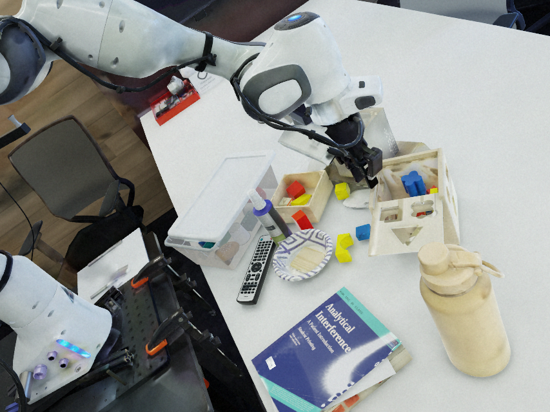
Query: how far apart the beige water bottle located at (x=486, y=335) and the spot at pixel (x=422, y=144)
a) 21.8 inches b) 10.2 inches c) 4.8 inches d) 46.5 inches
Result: a
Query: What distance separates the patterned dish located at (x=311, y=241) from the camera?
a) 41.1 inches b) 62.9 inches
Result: a
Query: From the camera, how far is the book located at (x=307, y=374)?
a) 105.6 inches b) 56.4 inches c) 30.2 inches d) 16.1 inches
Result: c
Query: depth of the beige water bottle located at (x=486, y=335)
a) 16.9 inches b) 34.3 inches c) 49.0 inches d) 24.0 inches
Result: d
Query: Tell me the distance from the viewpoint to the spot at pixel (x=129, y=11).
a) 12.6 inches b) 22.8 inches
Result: b
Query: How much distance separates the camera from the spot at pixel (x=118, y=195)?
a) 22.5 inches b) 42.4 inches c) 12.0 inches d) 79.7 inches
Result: d
